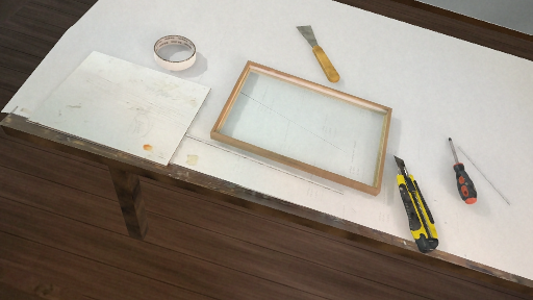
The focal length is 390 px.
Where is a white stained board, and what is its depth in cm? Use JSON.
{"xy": [140, 123], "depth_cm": 70.5}
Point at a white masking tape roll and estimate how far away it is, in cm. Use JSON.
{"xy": [173, 39], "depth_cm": 83.4}
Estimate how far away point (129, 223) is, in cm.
120.8
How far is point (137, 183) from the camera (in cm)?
106.9
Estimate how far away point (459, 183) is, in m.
0.722
